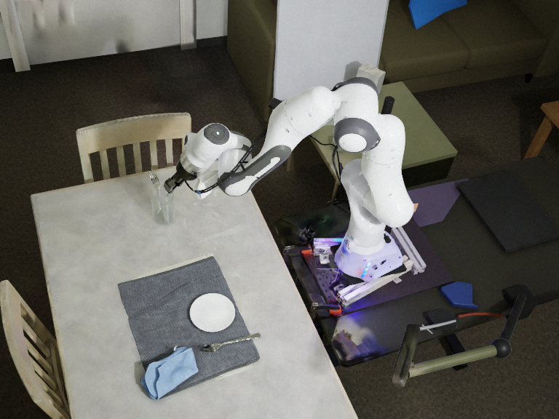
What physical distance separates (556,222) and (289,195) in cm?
138.6

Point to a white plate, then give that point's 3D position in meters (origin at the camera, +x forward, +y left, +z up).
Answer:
(216,310), at (2.056, 0.197, -0.315)

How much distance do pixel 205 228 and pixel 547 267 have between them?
1.213m

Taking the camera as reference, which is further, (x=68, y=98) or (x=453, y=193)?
(x=68, y=98)

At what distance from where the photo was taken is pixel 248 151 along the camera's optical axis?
5.865 feet

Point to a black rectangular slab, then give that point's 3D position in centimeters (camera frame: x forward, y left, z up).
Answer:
[497,206], at (246.9, -81.8, 1.0)

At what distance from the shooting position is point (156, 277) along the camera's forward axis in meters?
2.121

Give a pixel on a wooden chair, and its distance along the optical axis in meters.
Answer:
[17, 350], 1.777 meters

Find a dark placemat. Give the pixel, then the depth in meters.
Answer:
[167, 302], 2.065 meters

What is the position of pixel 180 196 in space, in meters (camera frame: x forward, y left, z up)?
(2.363, 0.354, 0.048)

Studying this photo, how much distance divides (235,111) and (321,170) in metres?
0.653

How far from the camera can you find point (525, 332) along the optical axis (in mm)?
3010

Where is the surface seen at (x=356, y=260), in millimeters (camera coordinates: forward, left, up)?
(2105, -245, -164)

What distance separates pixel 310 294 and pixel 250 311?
8.51 inches

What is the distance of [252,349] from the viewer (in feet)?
6.508

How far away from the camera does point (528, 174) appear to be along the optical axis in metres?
2.633

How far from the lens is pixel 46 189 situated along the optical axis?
10.865ft

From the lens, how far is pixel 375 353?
2.040 m

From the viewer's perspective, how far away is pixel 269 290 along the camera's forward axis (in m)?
2.131

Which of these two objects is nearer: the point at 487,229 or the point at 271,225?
the point at 487,229

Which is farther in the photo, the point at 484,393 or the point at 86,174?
the point at 484,393

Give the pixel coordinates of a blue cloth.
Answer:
[182,358]
